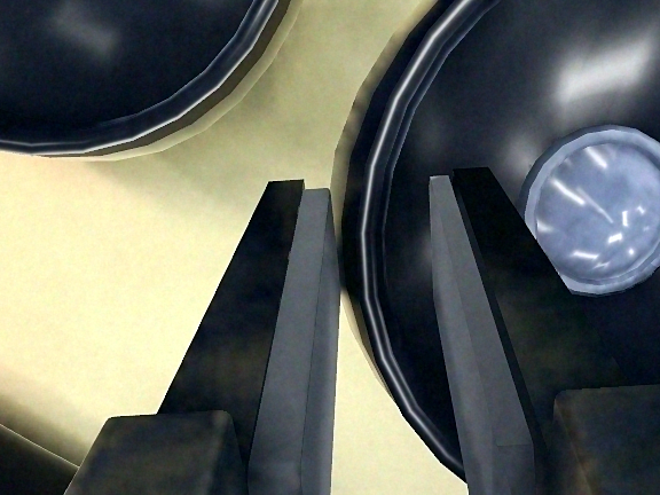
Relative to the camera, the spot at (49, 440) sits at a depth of 15.7cm.
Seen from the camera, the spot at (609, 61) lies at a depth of 8.4cm.
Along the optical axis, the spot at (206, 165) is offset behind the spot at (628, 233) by 5.6cm.
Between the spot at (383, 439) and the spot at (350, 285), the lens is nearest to the spot at (350, 285).
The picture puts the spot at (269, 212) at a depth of 6.7cm.
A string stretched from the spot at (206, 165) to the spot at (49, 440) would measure 7.5cm.
